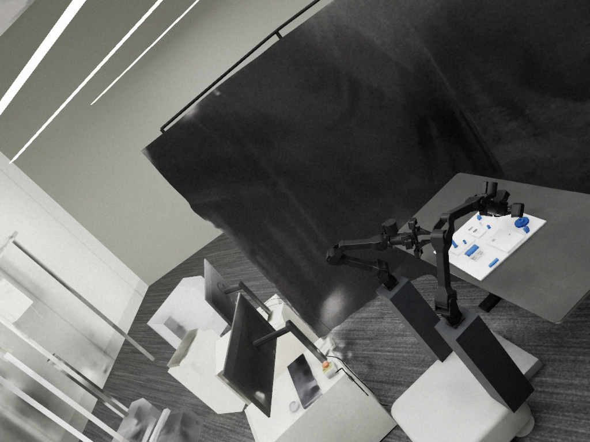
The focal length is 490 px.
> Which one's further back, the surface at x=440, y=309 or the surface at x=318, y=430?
the surface at x=318, y=430
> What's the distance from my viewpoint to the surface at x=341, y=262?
8 ft
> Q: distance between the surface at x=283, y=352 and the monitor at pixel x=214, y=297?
2 ft
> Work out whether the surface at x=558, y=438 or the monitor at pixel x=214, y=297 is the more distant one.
the monitor at pixel x=214, y=297
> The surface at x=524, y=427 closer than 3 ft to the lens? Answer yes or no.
no
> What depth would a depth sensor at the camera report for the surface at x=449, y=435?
7 ft
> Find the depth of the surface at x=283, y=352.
11 ft
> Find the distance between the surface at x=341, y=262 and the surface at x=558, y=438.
4 ft
